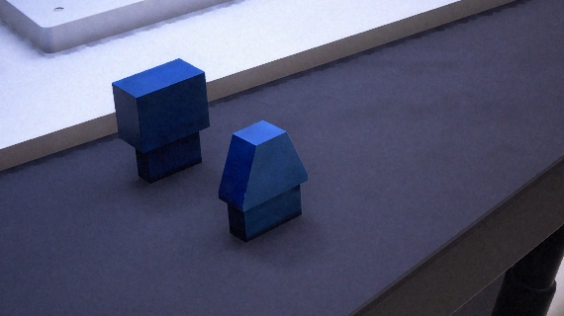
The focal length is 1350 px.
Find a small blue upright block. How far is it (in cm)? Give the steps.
Position in the image: (273, 194)
Edges: (219, 198), (299, 158)
Size in the image = √((299 − 219)² + (198 − 158)²) = 89 px
Actual size ≈ 2.2 cm
Distance = focal length × actual size / size in the image = 1350 × 2.2 / 89 = 33.4 cm
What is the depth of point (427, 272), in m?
0.32
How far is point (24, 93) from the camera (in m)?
0.39
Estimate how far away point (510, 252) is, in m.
0.35
